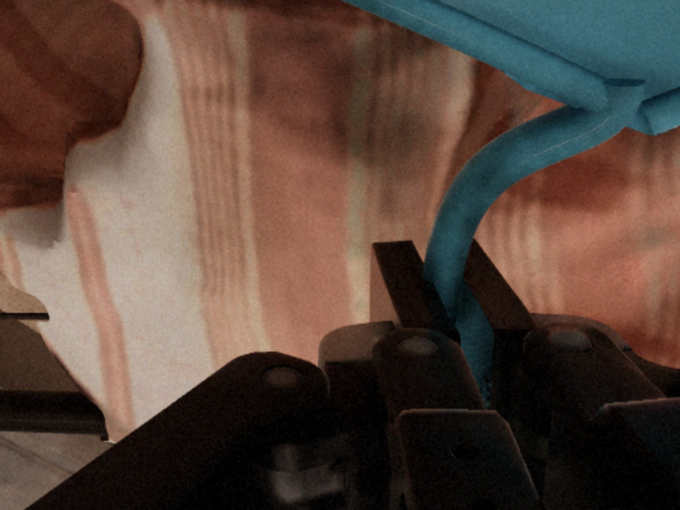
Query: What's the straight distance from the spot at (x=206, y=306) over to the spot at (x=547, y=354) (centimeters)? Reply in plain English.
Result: Best guess: 13.1 centimetres.
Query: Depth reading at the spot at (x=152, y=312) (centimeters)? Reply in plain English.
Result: The camera is 25.7 centimetres from the spot at (x=152, y=312).
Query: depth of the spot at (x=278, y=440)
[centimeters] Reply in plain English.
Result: 11.6 centimetres, roughly.
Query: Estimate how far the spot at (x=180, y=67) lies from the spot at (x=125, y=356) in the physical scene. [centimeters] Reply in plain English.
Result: Estimated: 10.4 centimetres.
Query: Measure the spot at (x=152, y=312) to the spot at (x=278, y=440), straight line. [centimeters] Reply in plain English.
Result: 14.8 centimetres
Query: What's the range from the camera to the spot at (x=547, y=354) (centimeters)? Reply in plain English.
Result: Its depth is about 12.7 centimetres.
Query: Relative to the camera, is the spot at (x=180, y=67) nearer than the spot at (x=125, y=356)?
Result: Yes.
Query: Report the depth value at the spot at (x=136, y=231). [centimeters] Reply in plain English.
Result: It's 23.9 centimetres away.
